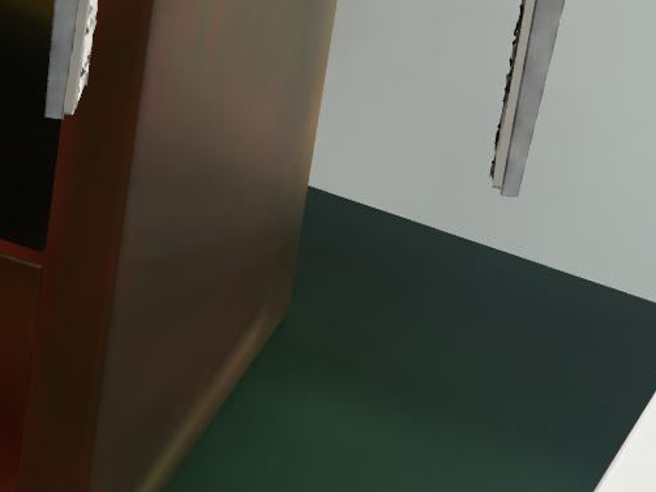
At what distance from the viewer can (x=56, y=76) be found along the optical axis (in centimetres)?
109.2

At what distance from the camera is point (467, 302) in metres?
2.719

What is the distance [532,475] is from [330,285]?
191mm

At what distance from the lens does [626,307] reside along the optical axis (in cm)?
273.6

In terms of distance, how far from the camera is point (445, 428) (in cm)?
261.7

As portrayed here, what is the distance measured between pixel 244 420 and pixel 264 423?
0.011 metres

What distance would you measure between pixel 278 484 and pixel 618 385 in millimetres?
225

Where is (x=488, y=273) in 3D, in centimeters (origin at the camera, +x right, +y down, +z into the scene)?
(9.1, 1.5, 274.5)

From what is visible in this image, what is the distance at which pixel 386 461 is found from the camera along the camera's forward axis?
8.483ft

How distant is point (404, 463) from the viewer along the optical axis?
2586mm

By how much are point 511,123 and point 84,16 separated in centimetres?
9.9

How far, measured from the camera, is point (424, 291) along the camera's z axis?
272.2 centimetres

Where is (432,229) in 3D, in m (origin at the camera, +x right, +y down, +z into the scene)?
(0.060, -0.010, 2.775)

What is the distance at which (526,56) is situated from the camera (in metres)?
1.082

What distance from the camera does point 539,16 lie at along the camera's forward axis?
3.536 ft

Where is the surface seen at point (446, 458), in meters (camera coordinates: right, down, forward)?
(0.063, 0.114, 2.595)
